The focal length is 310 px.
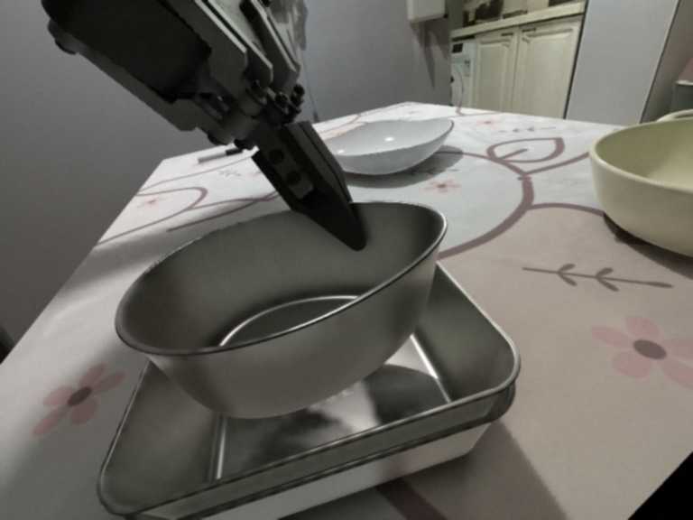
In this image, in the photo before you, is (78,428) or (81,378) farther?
(81,378)

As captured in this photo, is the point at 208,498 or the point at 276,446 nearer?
the point at 208,498

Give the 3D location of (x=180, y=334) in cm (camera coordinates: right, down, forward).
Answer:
(-6.8, 3.0, 12.9)

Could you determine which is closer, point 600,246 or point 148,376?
point 148,376

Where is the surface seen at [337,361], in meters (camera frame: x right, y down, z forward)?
(-0.003, 0.031, 0.096)

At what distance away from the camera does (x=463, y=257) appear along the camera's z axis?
0.242 meters

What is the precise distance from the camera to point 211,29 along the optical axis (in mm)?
91

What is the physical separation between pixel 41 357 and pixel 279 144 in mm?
249

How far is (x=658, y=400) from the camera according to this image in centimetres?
13.4

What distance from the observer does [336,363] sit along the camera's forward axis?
96 millimetres

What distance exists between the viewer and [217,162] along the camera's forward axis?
0.680 metres

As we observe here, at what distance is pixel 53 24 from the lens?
0.285 feet

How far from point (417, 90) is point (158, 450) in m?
1.360

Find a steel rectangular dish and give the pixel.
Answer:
[439, 446]

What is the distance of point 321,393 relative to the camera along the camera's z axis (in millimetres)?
103

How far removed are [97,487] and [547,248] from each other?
27.3 centimetres

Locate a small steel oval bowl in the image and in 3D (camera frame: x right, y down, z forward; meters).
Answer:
[283,306], at (-0.032, 0.023, 0.158)

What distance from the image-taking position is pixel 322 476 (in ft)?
0.298

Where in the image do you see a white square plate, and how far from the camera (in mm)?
(400, 139), 523 mm

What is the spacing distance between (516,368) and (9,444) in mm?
254
